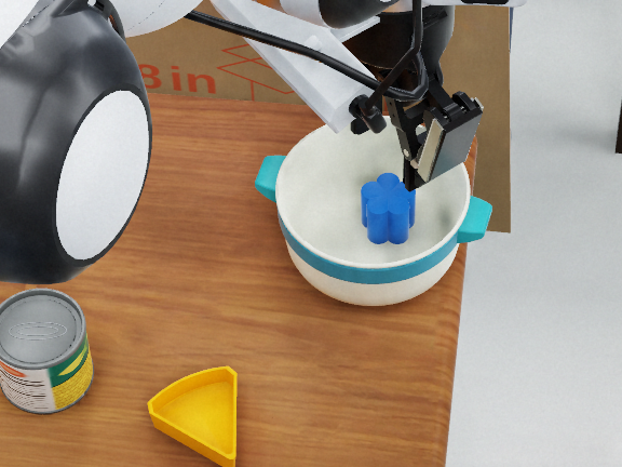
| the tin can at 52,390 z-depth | 1.42 m |
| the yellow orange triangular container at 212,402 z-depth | 1.44 m |
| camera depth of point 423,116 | 1.36 m |
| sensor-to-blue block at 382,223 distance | 1.49 m |
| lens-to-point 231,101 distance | 1.60 m |
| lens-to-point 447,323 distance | 1.48 m |
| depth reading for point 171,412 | 1.43 m |
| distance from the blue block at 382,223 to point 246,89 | 0.18 m |
